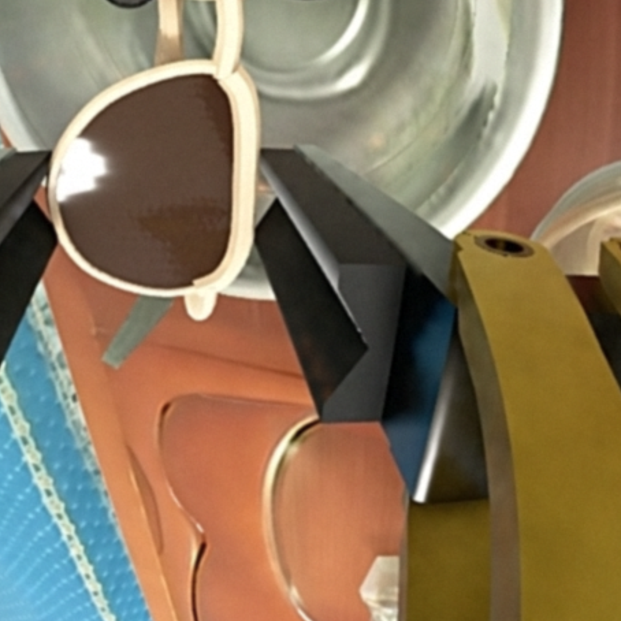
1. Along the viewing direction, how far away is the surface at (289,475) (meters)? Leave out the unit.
0.409
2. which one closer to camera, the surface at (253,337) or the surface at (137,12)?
surface at (137,12)
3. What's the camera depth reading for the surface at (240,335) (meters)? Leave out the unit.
0.355
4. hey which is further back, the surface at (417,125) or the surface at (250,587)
surface at (250,587)
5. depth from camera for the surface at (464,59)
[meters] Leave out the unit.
0.208
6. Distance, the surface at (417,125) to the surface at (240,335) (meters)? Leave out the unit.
0.168
